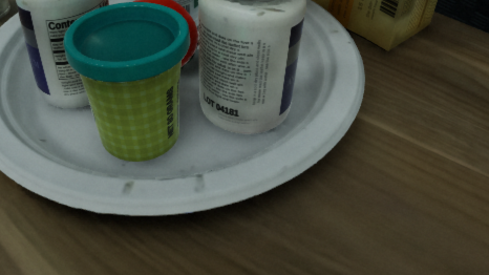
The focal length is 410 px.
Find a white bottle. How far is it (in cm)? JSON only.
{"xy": [241, 43], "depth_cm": 16.1}
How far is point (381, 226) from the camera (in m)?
0.159
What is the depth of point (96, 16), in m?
0.163
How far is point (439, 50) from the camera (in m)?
0.278
